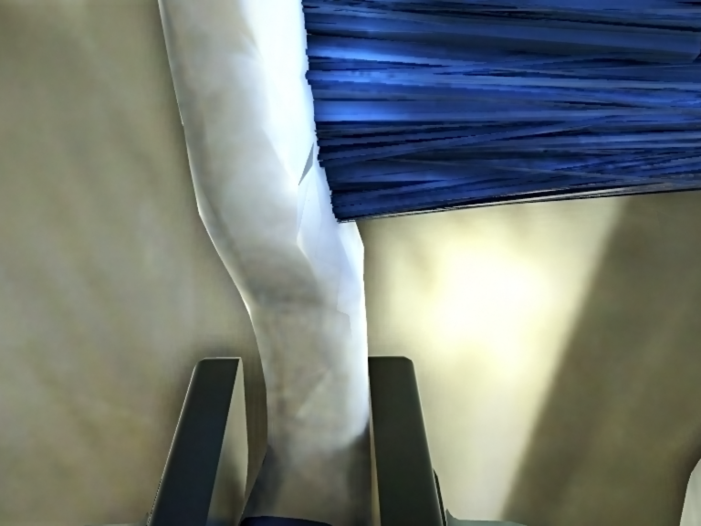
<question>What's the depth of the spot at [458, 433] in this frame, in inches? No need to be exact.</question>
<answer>5 in</answer>
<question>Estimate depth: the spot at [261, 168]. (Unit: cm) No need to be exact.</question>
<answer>6 cm</answer>
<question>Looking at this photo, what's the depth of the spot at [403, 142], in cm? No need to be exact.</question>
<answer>7 cm</answer>
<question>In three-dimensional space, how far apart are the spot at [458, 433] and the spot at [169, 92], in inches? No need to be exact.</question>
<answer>3 in</answer>
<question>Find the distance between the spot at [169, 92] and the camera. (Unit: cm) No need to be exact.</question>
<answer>9 cm</answer>
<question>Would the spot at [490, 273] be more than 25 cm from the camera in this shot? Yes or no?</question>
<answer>No</answer>
